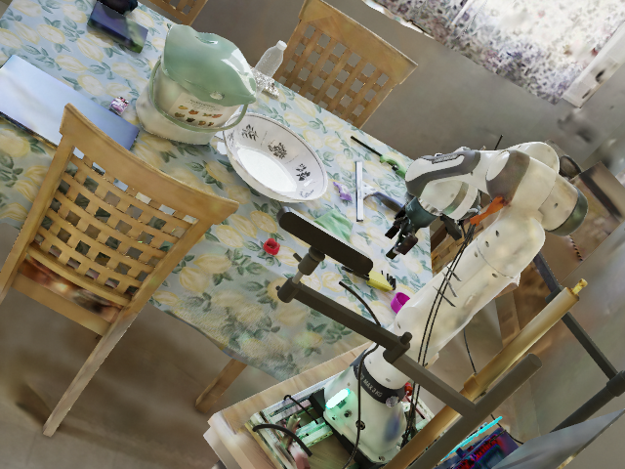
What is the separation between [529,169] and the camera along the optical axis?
2.001m

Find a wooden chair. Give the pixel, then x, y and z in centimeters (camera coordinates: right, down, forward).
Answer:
(70, 300), at (-61.0, 16.6, 261.4)

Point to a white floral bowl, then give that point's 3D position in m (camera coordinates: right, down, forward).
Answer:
(299, 180), at (-0.037, -0.151, 2.895)

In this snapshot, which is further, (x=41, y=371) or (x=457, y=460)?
(x=41, y=371)

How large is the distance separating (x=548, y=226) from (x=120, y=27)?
1.433 meters

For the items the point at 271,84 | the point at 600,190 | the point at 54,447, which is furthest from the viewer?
the point at 600,190

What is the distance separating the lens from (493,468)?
2.104 meters

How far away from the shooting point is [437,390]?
5.722ft

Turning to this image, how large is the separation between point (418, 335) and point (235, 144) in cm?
100.1

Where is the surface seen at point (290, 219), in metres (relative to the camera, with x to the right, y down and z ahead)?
(-0.034, -0.023, 1.598)

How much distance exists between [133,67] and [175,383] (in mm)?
995

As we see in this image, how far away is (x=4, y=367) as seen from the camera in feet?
9.506

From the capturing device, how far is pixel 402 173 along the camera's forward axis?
3.277 metres

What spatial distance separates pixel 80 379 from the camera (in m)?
2.719

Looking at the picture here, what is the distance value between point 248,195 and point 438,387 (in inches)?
44.30

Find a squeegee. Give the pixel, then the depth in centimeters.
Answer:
(360, 192), 305.3 centimeters

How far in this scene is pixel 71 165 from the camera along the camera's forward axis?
2415 mm

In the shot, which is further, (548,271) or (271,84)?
(271,84)

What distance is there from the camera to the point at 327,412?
2264 millimetres

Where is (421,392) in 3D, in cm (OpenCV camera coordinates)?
(41.0, 59.3, 389.7)
